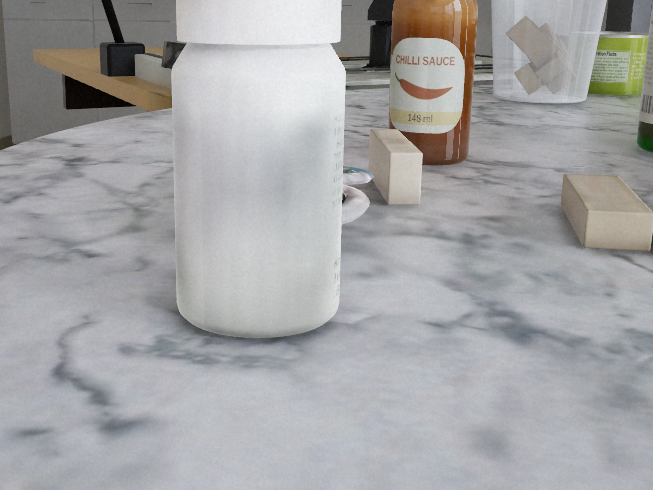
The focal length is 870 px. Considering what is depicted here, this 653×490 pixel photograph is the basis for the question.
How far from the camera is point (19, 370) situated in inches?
8.88

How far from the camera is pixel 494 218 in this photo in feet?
1.29

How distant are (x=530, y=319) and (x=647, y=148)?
335 millimetres

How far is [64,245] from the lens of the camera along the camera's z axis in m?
0.34

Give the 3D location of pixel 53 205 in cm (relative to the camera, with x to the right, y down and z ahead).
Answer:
(-12.7, -1.8, 39.9)

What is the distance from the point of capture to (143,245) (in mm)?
340

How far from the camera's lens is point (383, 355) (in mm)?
243

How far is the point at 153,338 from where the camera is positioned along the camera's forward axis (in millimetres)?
249

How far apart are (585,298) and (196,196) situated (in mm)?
136

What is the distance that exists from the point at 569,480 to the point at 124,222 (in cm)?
24.1

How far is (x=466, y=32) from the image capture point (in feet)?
1.62

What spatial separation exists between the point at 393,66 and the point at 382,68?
0.59 meters

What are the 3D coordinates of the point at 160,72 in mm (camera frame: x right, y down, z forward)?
(-230, -239, 1191)

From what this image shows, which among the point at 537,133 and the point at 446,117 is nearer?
the point at 446,117

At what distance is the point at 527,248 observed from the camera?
0.35 meters

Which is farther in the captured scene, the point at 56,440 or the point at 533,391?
the point at 533,391

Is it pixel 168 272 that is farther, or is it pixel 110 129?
pixel 110 129
